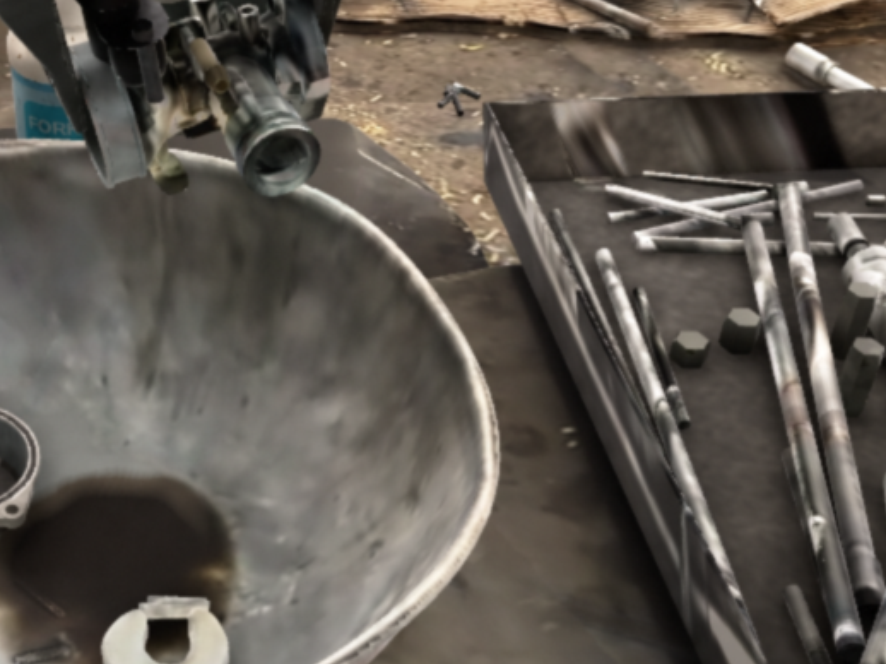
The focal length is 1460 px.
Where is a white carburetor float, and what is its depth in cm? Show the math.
Position in the image: (129, 649)
Edges: (103, 652), (229, 652)
Size in the image = 229 - 103 = 126 px
Real size ≈ 4.0 cm
Depth = focal length · real size / size in the image = 1460 · 4.0 / 126 = 46.3 cm
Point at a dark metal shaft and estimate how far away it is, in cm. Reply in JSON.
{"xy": [678, 399], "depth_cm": 57.6}
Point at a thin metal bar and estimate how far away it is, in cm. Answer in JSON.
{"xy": [673, 177], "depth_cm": 70.6}
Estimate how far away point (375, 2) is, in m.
1.00
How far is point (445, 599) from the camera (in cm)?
50.6
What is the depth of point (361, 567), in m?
0.47
